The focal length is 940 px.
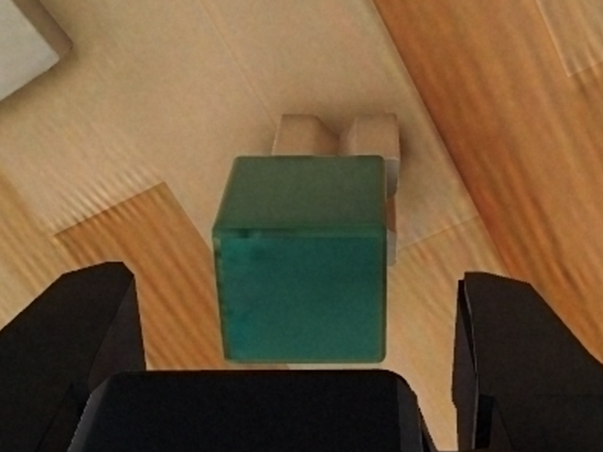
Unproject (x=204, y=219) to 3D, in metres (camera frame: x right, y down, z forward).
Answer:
(-0.022, -0.001, 0.219)

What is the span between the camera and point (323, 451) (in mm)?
74

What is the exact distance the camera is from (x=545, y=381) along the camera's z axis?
4.65 inches

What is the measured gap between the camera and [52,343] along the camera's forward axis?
0.422ft

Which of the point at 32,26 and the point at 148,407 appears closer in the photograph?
the point at 148,407

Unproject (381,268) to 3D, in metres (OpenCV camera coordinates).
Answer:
(0.013, 0.007, 0.158)

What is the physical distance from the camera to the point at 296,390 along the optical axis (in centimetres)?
8.1

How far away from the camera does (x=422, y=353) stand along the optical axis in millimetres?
233

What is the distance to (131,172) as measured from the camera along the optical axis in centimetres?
21.5

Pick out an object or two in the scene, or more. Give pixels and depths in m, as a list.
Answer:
- green block (303, 282): 0.160 m

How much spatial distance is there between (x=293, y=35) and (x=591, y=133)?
0.223 ft

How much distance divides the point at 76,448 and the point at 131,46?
5.42 inches

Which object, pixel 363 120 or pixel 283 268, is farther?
pixel 363 120

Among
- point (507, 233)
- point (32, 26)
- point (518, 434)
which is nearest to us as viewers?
point (518, 434)

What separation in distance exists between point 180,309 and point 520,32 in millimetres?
103

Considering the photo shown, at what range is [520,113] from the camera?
202 millimetres

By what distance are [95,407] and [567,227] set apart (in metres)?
0.156

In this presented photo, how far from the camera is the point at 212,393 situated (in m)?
0.081
